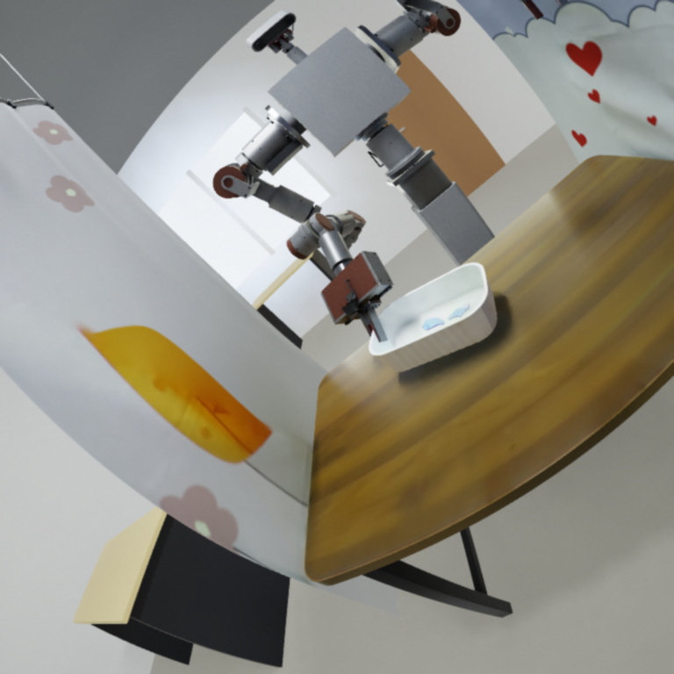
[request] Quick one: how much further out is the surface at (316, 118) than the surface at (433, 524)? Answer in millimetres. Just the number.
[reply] 399
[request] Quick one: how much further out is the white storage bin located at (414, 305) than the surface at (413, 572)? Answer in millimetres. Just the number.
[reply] 164
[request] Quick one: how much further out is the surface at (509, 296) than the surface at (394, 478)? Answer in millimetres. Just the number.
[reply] 95
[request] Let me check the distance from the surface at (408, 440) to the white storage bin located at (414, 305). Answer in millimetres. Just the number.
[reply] 292
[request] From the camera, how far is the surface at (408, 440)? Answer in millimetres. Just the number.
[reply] 541
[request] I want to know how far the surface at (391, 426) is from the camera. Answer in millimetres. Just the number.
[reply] 601
